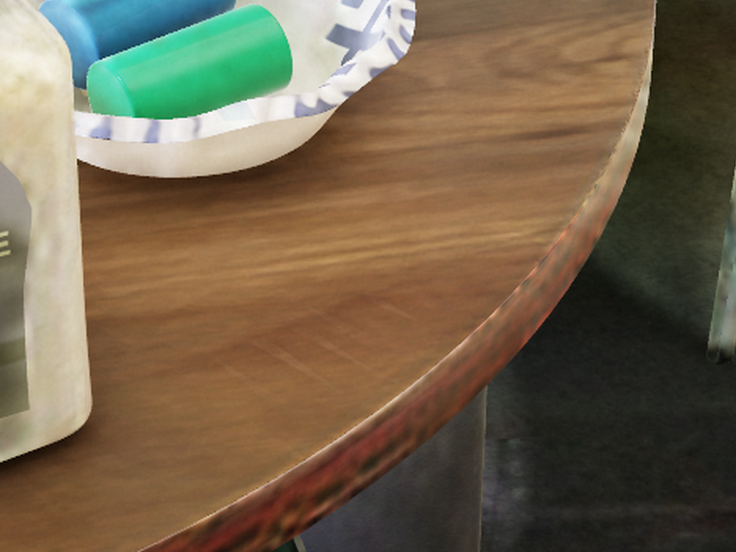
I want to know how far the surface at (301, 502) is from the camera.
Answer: 82 cm, roughly.
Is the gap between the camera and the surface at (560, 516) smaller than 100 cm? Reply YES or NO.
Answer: NO
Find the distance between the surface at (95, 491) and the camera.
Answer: Looks like 80 cm.
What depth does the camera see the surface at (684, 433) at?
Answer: Roughly 250 cm.
